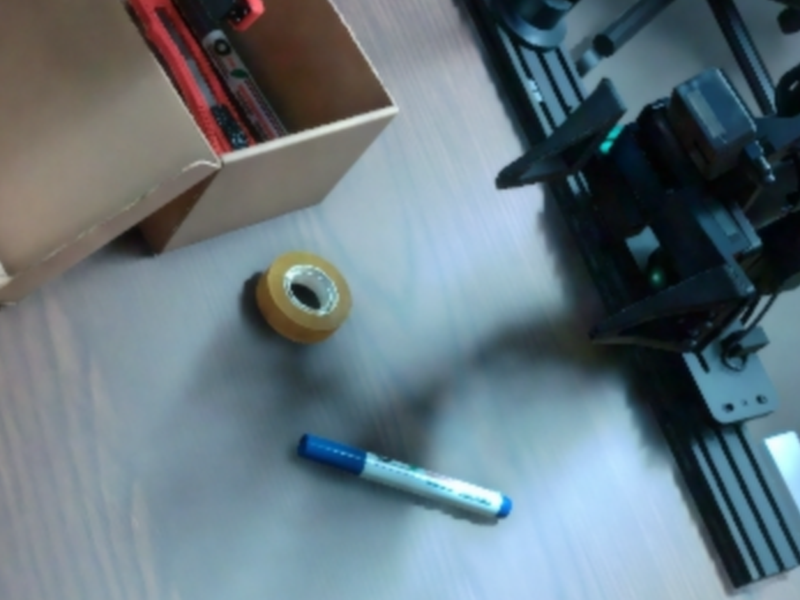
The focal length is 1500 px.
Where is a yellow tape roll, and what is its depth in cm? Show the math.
Position in the image: (328, 278)
Opposite edges: (272, 265), (336, 329)
Apparent span = sqrt((336 - 272)^2 + (329 - 265)^2) = 91 px
Physical span ≈ 5.4 cm
Distance from the camera = focal length * physical span / apparent span = 1500 * 5.4 / 91 = 89.0 cm
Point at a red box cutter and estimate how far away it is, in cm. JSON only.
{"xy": [183, 45], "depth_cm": 94.6}
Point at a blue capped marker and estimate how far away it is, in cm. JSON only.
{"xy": [379, 469], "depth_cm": 87.6}
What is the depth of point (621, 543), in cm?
96.9
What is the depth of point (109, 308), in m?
0.847
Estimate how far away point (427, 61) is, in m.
1.074
